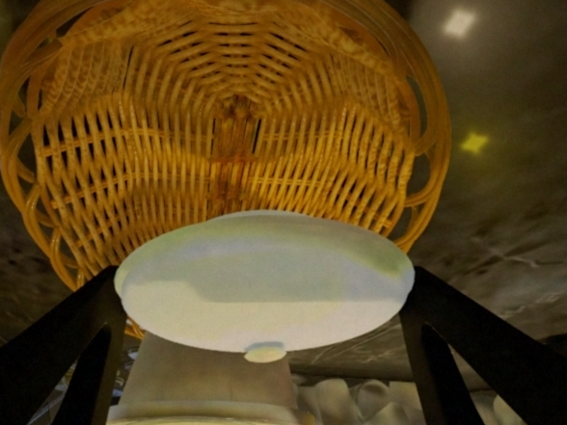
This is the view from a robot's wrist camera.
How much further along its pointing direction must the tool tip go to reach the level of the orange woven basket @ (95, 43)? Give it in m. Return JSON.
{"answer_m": 0.046}

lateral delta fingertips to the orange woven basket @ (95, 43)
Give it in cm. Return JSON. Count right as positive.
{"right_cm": -4.9}

